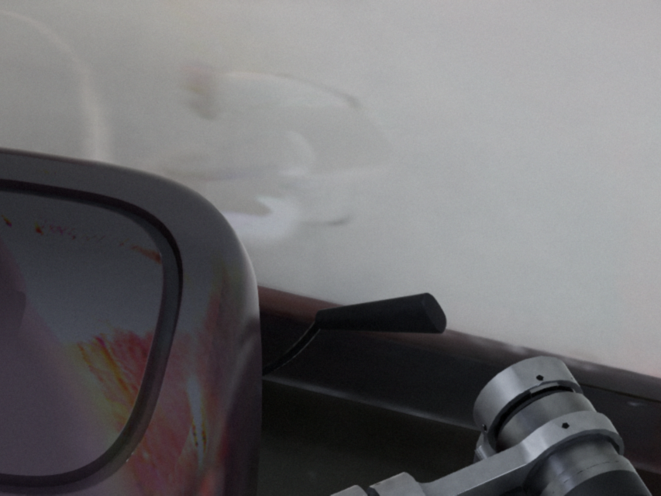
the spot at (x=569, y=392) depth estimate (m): 1.29
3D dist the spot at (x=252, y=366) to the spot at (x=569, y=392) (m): 0.25
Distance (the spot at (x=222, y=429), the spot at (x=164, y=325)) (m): 0.07
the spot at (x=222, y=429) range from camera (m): 1.43
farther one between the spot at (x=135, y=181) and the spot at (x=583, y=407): spot at (x=135, y=181)
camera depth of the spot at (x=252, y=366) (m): 1.49
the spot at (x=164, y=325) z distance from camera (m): 1.46
